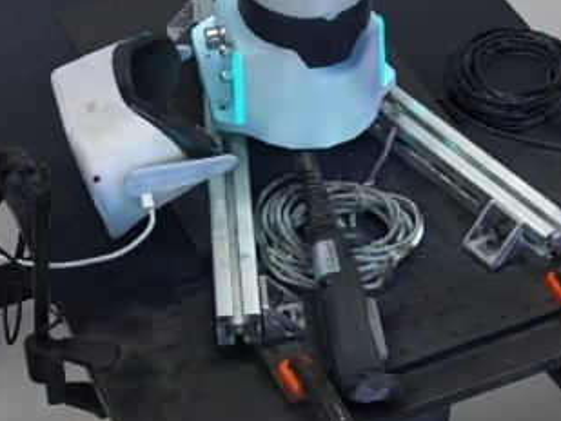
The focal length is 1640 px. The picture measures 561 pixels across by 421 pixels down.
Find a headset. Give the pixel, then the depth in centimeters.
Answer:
(113,118), 142.1 centimeters

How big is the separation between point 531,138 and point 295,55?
298mm

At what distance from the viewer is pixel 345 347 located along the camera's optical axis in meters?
1.384

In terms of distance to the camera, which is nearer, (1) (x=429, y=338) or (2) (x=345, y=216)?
(1) (x=429, y=338)

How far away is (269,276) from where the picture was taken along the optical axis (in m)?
1.487

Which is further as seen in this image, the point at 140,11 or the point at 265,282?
the point at 140,11

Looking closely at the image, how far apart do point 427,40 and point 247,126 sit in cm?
30.2

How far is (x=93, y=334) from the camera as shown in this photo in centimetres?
144.7

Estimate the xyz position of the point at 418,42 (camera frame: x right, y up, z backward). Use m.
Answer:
(0.147, 0.179, -1.751)

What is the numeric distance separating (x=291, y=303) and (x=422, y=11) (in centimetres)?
47.5

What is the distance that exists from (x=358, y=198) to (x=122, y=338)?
26.3 cm

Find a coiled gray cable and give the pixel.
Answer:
[387, 254]

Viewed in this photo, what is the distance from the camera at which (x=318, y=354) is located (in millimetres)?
1418

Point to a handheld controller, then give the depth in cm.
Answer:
[345,325], 139.6 cm

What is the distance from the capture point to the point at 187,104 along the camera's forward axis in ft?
5.464

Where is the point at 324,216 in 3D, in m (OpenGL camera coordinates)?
(0.039, -0.006, -1.472)

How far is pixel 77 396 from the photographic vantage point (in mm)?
1462

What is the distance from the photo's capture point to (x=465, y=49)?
1.725 metres

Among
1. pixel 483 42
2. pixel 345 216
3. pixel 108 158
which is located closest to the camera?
pixel 108 158

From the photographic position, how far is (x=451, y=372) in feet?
4.647
